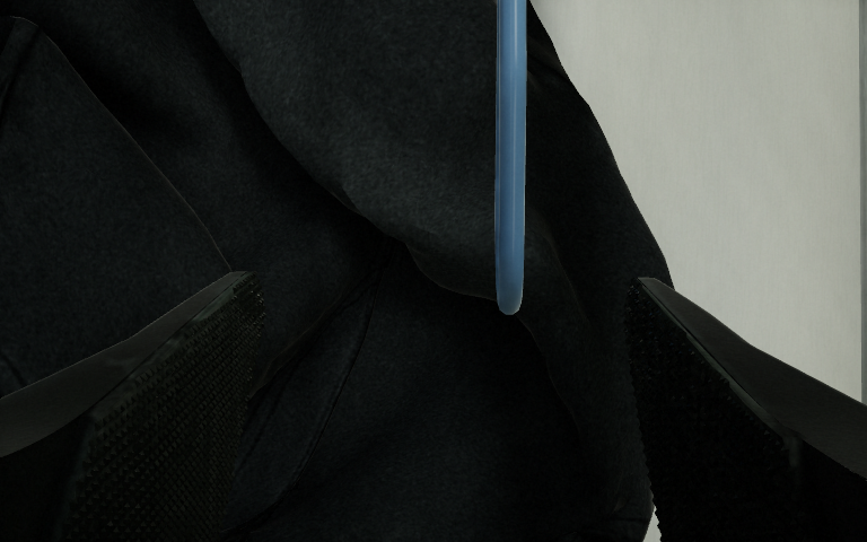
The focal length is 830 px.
From the tips of the fingers, how far is it to pixel <458, 8>? Report lengths in m. about 0.182 metres
How much distance separates the camera from pixel <51, 318>? Report lengths in m. about 0.254 metres
Distance the end effector must still advance to draw even with pixel <322, 346>? Report lengths in m. about 0.086 metres
In which direction and by how much should the end effector translate sideways to align with pixel <322, 346>? Report lengths in m. 0.049 metres to the left
Which direction and how far sideways to align the fingertips with pixel <51, 318>? Report lengths in m. 0.119 metres to the left
